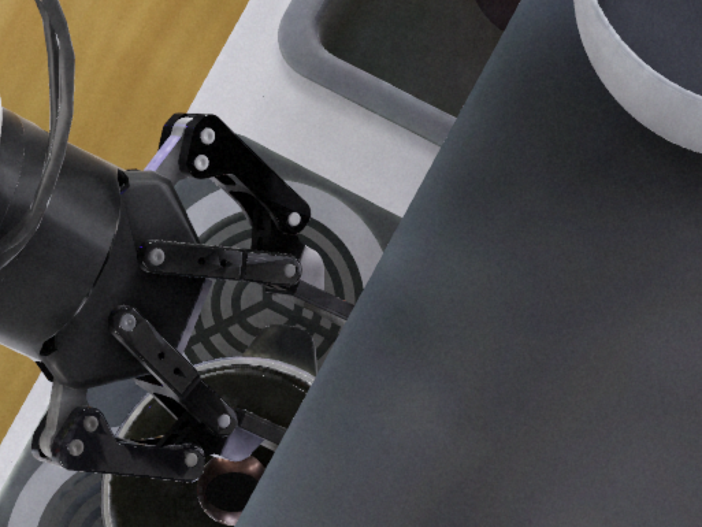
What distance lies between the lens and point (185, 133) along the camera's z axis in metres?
1.057

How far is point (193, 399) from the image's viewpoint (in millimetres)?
1060

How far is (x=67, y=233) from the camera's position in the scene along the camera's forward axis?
1.002 m

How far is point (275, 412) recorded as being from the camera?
4.178ft

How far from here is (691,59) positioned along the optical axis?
3.249ft

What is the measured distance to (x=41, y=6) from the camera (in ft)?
3.007

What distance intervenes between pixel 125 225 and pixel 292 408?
0.251 metres

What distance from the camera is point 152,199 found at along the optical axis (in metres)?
1.047

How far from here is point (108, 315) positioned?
1.042 m

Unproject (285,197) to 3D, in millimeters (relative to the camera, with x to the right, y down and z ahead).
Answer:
(-24, -24, 1072)

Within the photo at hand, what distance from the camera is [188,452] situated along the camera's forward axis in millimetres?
1060

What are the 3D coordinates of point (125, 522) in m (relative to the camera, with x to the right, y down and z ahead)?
(-0.098, 0.113, 1.271)

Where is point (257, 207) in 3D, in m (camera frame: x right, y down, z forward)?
(-0.035, -0.021, 1.087)

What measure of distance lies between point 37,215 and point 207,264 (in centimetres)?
11.2

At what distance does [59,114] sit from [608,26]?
0.583ft
